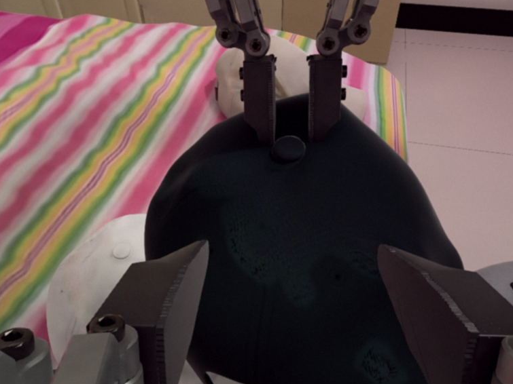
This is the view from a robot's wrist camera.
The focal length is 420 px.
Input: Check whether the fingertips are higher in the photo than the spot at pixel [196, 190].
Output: no
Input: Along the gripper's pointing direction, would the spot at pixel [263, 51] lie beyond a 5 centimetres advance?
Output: yes
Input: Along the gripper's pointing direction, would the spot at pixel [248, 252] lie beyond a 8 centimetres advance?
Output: no
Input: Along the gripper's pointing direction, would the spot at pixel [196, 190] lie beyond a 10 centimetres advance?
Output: no
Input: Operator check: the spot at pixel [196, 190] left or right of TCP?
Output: left
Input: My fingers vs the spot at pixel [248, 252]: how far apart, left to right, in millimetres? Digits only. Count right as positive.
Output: -16
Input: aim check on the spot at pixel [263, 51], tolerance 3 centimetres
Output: no
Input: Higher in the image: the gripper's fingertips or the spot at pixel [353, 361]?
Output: the gripper's fingertips
